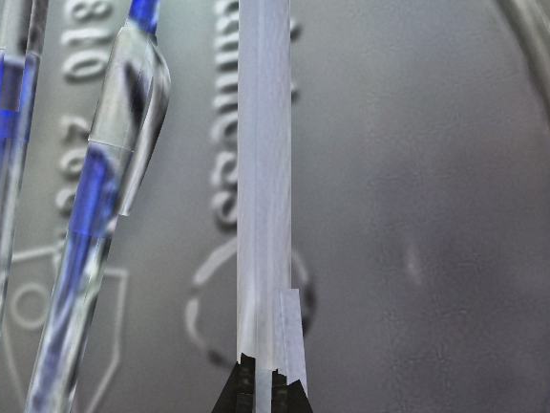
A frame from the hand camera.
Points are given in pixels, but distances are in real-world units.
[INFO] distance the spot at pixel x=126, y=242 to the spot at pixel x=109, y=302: 14 millimeters.
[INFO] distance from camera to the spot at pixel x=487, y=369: 163 millimeters.
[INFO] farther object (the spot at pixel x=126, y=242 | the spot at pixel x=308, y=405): The spot at pixel x=126, y=242.
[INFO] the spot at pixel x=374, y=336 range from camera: 170 millimeters.
